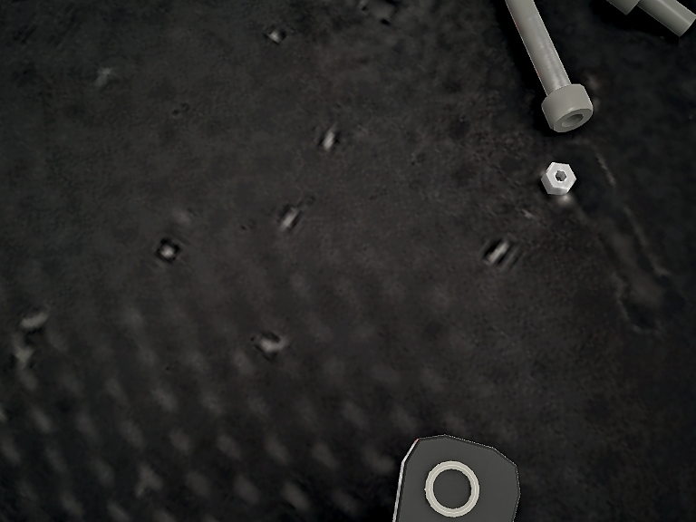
- What's the distance to pixel 526,48 from the camera position? Roughly is fine.
- 15 centimetres or so.
- What's the distance to pixel 437,491 from the camera position? Roughly is fine.
- 11 centimetres or so.
- What's the distance to the long bolt seen at 568,97 from the camera position? Roughly is fine.
- 14 centimetres or so.
- What's the distance to the small nut seen at 557,188 from the camera position? Roughly is fine.
- 15 centimetres or so.
- What's the distance to pixel 584,102 from the camera position? Roughly is fine.
- 14 centimetres or so.
